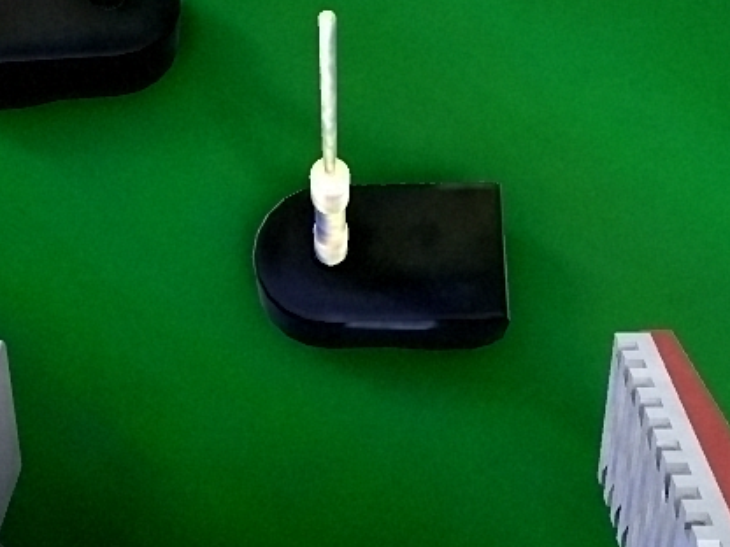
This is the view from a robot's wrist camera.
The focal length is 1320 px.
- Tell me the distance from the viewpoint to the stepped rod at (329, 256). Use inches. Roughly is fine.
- Around 9 in.
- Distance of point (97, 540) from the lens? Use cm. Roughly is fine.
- Estimated at 23 cm.
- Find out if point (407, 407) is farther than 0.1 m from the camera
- yes
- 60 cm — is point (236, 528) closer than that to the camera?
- yes
